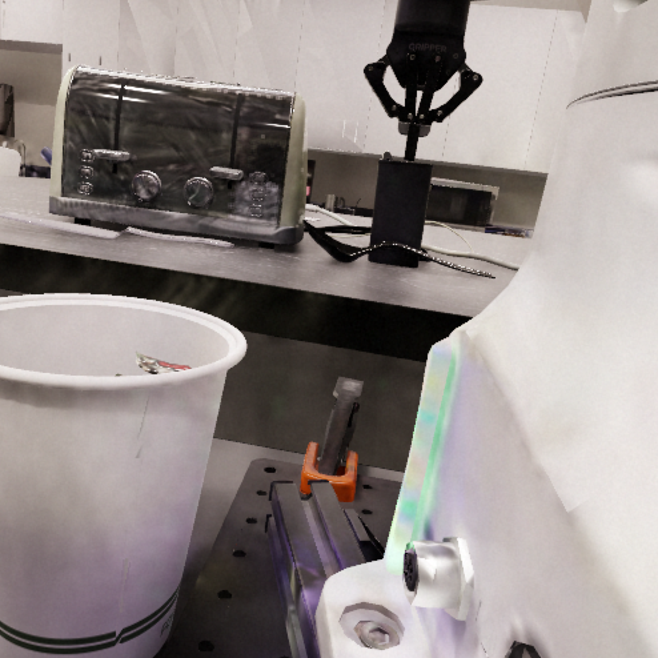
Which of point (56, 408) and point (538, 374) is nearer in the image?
point (538, 374)

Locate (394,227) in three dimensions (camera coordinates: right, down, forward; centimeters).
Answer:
(7.1, -11.2, 66.3)

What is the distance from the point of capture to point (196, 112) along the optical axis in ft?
2.058

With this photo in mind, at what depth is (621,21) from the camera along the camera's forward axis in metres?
0.119

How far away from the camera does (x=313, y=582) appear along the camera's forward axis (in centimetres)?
18.6

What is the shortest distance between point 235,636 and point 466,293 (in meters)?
0.393

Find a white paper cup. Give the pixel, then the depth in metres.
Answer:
(41, 498), 0.149 metres

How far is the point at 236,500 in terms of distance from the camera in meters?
0.273

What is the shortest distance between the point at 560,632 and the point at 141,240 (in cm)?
57.4

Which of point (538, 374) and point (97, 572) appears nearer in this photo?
point (538, 374)

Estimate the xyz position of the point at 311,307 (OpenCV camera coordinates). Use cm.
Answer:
(-1.4, -1.6, 43.3)

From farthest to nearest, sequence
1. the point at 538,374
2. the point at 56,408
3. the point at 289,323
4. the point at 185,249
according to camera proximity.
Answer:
the point at 185,249, the point at 289,323, the point at 56,408, the point at 538,374

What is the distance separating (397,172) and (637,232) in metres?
0.564

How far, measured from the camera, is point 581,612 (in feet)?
0.283

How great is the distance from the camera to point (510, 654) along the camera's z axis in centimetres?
10.7

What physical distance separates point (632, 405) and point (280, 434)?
0.956 meters

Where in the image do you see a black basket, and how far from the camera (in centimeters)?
[400, 212], 65.9 centimeters

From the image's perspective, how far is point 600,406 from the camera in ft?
0.323

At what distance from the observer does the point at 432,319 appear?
16.58 inches
